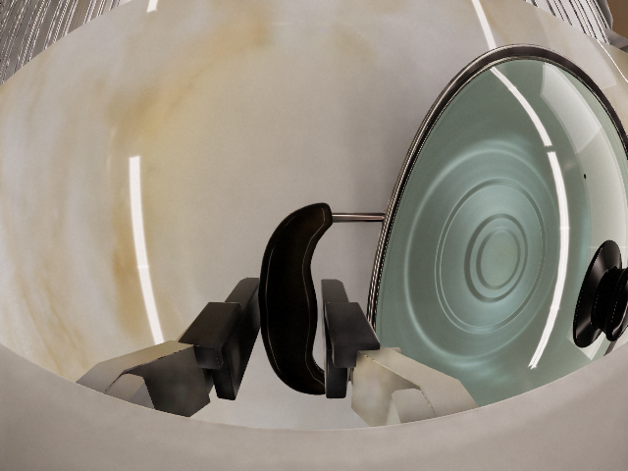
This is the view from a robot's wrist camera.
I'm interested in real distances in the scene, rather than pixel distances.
line length pixel (408, 38) to pixel (546, 418)	23.9 centimetres
3D distance between pixel (123, 127) and pixel (200, 330)	20.3 centimetres
camera depth of pixel (123, 127)	17.2 centimetres
